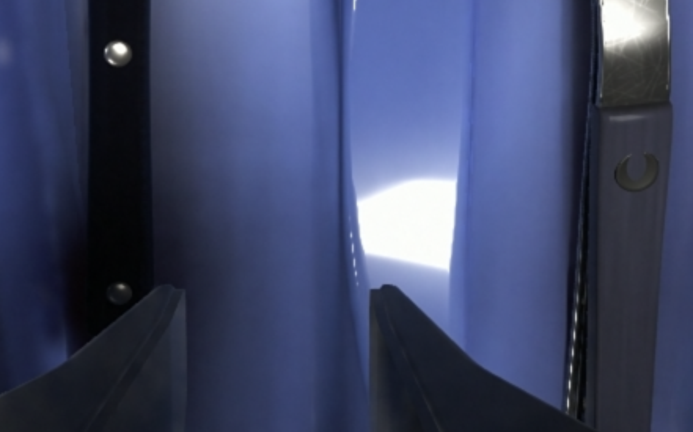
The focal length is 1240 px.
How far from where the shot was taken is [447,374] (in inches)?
3.77

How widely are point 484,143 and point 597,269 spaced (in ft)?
0.093

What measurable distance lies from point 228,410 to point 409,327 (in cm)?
12.5

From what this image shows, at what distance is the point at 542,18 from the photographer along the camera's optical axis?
207 millimetres

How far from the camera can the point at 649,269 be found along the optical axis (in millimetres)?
211

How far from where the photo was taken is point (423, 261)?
0.693 ft

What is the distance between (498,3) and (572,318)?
59 mm

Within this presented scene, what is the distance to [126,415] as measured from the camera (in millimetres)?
93

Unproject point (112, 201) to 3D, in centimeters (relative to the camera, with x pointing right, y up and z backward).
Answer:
(-3.8, 0.2, -20.2)

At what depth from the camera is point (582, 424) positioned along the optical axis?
0.085 metres

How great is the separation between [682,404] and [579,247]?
0.042m

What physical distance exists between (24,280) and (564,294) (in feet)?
0.321

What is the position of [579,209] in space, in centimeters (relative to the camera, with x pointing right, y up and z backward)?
(4.1, 0.1, -22.0)

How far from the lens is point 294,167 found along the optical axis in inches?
8.38

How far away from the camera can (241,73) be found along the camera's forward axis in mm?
205

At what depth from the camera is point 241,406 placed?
228mm

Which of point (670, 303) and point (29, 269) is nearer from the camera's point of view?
point (29, 269)

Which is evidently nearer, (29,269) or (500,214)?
(29,269)

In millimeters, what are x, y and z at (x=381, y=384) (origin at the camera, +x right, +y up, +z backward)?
(3, -15, -110)

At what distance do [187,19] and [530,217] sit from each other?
0.227 ft
